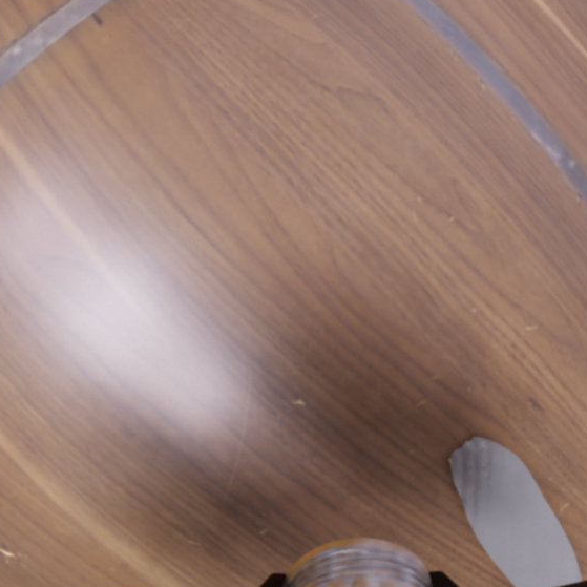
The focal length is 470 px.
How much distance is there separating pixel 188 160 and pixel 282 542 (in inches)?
8.05

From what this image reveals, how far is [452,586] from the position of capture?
101 millimetres

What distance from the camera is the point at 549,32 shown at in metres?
0.270

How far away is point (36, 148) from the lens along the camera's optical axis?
0.701 ft

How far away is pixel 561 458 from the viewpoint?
0.847 ft

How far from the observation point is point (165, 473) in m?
0.220

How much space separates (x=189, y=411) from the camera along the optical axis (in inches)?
8.80

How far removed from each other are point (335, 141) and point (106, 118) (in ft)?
0.402

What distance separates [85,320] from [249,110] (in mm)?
135

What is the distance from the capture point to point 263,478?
8.98 inches

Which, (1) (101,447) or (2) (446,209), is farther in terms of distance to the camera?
(2) (446,209)

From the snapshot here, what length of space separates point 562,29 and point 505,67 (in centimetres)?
8.0

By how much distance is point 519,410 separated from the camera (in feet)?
0.831

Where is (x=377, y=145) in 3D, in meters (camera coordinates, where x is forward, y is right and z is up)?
(0.244, 0.045, 0.080)

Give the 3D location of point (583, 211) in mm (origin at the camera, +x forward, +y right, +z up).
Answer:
(267, 191, 52)

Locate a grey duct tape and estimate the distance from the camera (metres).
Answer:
[481,482], 0.247 metres

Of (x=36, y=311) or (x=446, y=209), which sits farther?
(x=446, y=209)
